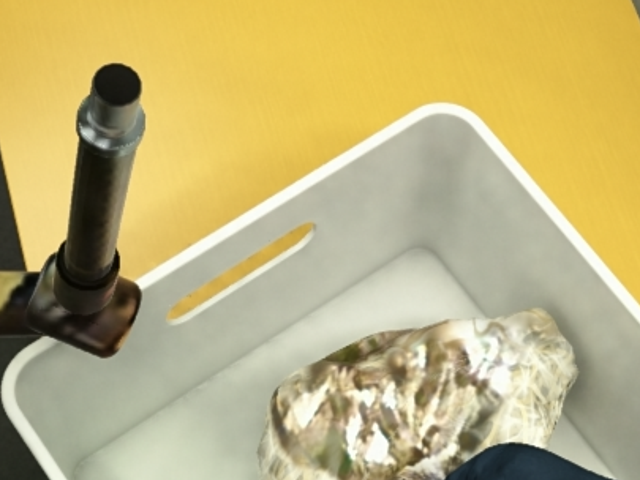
**Question:** Estimate the camera's range to the point at (623, 185). Reply in plain English.
**Answer:** Roughly 37.4 in.

**Question:** What's the spatial distance between the point at (623, 185) and the point at (560, 182)? Reply in plain English.
**Answer:** Estimated: 1.7 in.

**Question:** How distant is the point at (368, 92) from the point at (514, 251)? Reply in plain English.
**Answer:** 8.1 in or so.

**Question:** Depth to the point at (212, 419), please. Reply in plain English.
**Answer:** I'd estimate 34.2 in.

